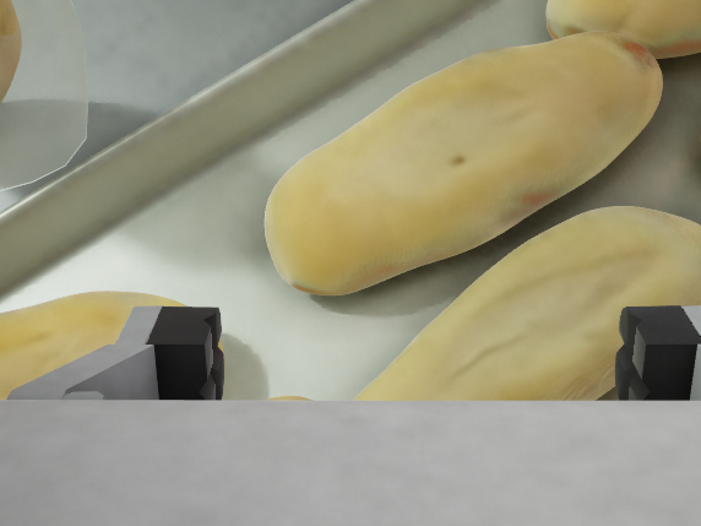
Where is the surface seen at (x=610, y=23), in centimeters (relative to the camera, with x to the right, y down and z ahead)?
(9.6, -8.8, 38.0)

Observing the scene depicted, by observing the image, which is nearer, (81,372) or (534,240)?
(81,372)

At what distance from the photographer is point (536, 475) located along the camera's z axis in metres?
0.117

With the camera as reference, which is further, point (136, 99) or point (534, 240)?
point (136, 99)

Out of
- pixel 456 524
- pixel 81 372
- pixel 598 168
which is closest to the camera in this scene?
pixel 456 524

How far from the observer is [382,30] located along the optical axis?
416mm

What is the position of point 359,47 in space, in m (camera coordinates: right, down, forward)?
(0.004, -0.086, 0.416)

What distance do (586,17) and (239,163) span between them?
145 mm

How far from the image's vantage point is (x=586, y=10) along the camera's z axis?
15.05 inches

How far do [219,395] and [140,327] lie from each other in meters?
0.021

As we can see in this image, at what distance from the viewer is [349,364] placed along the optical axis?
0.375 meters

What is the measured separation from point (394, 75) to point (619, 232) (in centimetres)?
13.0

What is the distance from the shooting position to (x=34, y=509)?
113mm

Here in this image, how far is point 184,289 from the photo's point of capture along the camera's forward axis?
15.66 inches

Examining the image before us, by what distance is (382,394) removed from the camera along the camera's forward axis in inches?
13.15

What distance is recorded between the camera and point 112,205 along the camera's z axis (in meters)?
0.410

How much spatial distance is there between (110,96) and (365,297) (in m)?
0.147

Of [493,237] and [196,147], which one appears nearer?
[493,237]

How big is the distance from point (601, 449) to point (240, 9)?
0.360 metres

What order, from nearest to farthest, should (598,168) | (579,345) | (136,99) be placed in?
(579,345)
(598,168)
(136,99)

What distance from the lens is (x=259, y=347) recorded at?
38.4 centimetres

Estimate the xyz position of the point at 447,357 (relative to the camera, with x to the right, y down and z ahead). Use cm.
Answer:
(3.1, 3.0, 32.9)

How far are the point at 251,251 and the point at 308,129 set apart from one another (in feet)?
0.185
